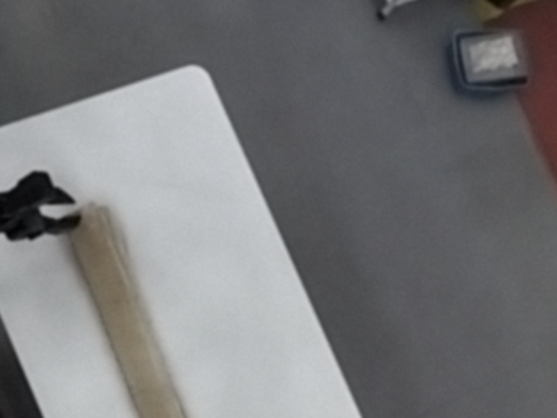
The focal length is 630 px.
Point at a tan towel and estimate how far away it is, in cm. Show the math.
Position in the image: (129, 341)
Endpoints: (135, 409), (176, 393)
Apparent size = √((176 - 135)² + (409 - 393)²) = 44 px
True size ≈ 8.5 cm
Depth = focal length × true size / apparent size = 630 × 8.5 / 44 = 121.7 cm
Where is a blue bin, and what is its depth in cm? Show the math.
Position in the image: (484, 57)
Endpoints: (449, 69), (527, 54)
Apparent size = √((527 - 449)² + (69 - 54)²) = 79 px
True size ≈ 29.1 cm
Depth = focal length × true size / apparent size = 630 × 29.1 / 79 = 232.1 cm
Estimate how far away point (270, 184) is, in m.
2.241
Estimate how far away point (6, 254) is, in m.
1.248
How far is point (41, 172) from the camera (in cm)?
100.5
